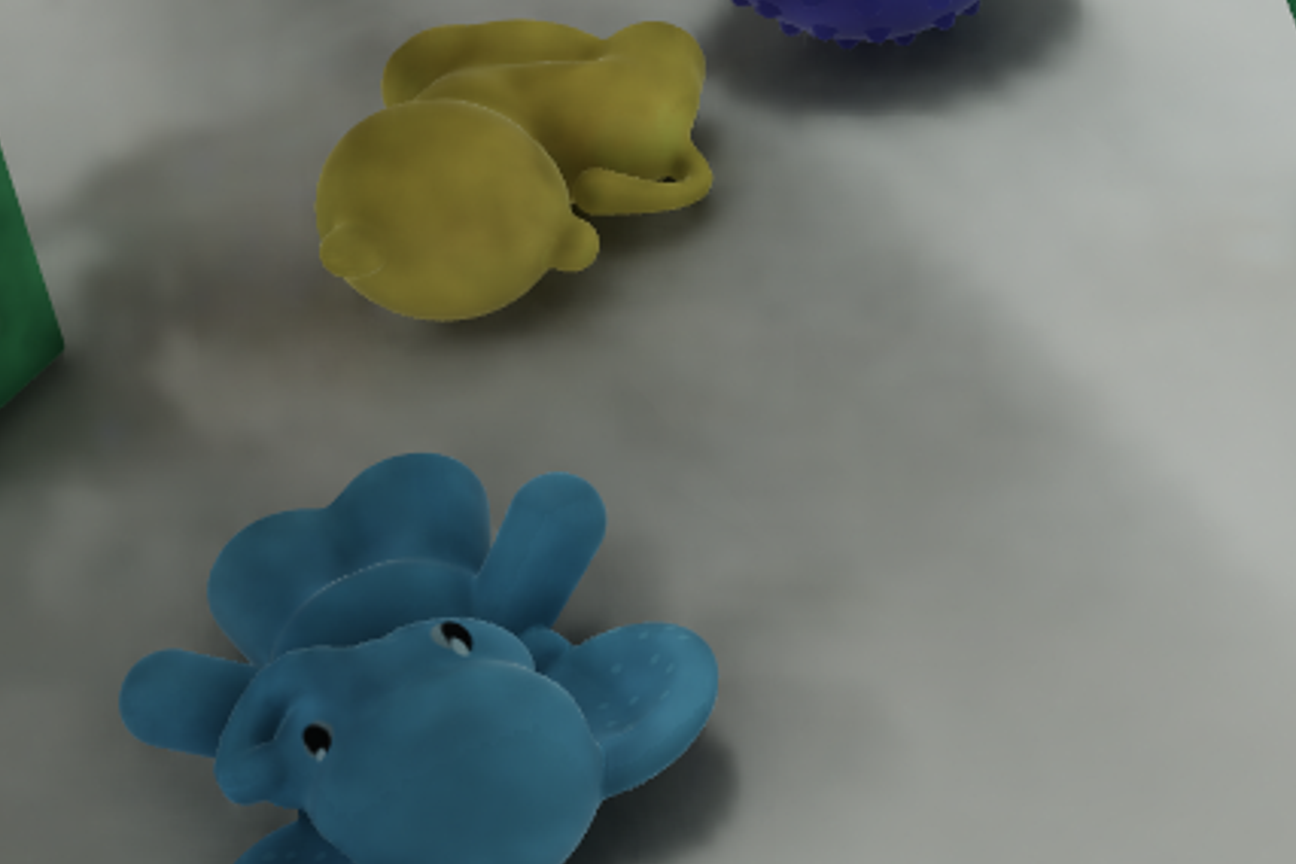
Question: Please compute the straight-line distance between the light blue toy @ x=372, y=661 and the yellow toy @ x=515, y=165. Use cm. Digits only.
Answer: 14.1

Question: open gripper how much for the yellow toy @ x=515, y=165 in cm? Digits only.
Answer: 7.9

Question: Camera-wise, the yellow toy @ x=515, y=165 or the light blue toy @ x=372, y=661, which is closer?
Answer: light blue toy

